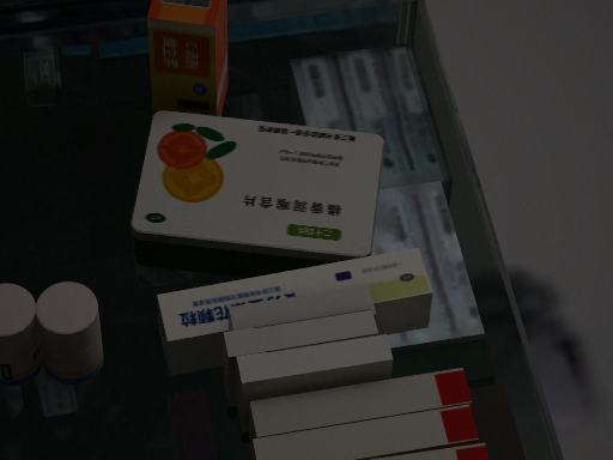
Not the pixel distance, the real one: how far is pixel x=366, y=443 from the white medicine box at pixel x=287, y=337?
0.3 ft
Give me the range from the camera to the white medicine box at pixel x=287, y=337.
4.2 ft
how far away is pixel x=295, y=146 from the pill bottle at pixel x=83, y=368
0.7 ft
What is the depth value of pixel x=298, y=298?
4.3 ft
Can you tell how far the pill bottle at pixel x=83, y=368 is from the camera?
4.4 ft
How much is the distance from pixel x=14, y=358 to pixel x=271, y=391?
0.6 ft
